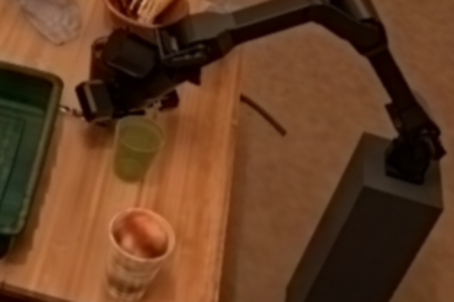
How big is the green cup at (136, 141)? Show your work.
Actual size ≈ 10.2 cm
Opposite edges: (118, 178), (148, 118)
Size in pixels = sqrt((148 - 118)^2 + (178 - 118)^2) = 67 px
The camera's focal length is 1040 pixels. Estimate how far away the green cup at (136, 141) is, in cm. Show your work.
Depth = focal length * actual size / size in pixels = 1040 * 10.2 / 67 = 158.3 cm
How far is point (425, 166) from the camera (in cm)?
176.5
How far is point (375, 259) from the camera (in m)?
1.835
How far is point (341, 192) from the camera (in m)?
1.883
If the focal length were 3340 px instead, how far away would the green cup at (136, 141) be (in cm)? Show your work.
Depth = focal length * actual size / size in pixels = 3340 * 10.2 / 67 = 508.5 cm
